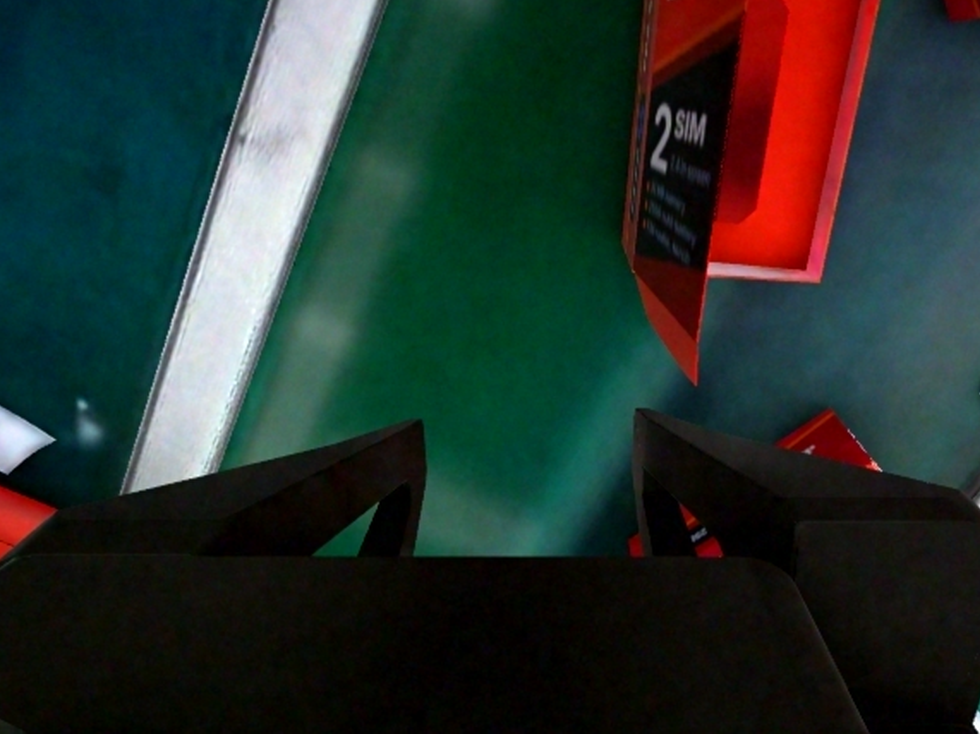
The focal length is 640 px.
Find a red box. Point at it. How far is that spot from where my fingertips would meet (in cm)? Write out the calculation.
Where the fingertips would meet: at (528, 442), depth ≈ 13.5 cm
Red box: at (764, 179), depth ≈ 27.6 cm
Forward = object depth - fingertip depth = 27.6 - 13.5 = 14.1 cm
Right of the fingertips ≈ 9.7 cm
Down from the fingertips ≈ -8.7 cm
Total distance = sqrt(forward^2 + right^2 + down^2) = sqrt(14.1^2 + 9.7^2 + (-8.7)^2) = 19.2 cm
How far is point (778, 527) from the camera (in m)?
0.057
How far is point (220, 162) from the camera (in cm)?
30.3
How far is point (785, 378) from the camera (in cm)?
35.0
